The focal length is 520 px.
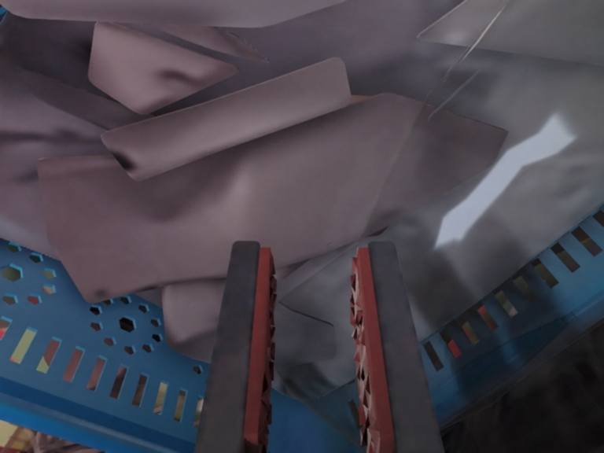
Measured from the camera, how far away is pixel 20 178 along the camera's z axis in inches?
6.06

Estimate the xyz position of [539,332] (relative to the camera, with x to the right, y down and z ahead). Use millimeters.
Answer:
(77, 34, 168)

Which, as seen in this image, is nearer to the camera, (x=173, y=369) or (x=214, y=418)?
(x=214, y=418)

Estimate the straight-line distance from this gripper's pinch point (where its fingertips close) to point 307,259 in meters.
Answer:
0.06

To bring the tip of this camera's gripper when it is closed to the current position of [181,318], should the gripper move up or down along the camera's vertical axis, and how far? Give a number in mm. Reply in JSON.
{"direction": "down", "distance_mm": 22}

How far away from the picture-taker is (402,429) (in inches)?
2.90

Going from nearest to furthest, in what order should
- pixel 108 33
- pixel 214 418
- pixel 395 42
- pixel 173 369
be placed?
pixel 214 418, pixel 108 33, pixel 395 42, pixel 173 369

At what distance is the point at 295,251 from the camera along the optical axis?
0.16 metres

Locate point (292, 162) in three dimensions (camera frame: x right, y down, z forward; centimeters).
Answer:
(-0.3, -1.8, 14.7)

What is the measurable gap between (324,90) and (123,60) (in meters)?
0.05

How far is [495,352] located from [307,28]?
0.401ft

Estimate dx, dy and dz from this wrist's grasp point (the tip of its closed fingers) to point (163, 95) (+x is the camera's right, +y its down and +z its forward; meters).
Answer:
(-0.035, -0.040, 0.013)

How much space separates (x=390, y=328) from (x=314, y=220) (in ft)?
0.24

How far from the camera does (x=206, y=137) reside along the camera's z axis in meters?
0.13

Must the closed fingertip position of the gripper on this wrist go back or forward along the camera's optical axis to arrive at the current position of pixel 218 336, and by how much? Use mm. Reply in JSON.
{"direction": "back", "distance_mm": 23}

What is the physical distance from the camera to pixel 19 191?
15.7cm

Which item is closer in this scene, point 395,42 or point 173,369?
point 395,42

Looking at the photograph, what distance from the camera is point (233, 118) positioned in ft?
0.42

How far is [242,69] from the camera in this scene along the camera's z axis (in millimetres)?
136

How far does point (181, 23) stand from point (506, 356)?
0.15 meters

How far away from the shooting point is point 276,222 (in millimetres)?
156

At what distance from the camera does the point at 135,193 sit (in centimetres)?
15.6

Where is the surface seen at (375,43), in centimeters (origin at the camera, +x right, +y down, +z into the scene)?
(1.9, -4.7, 13.5)

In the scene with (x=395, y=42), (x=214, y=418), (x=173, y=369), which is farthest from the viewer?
(x=173, y=369)

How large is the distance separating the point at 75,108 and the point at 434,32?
9.1 centimetres

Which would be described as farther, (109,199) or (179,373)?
(179,373)
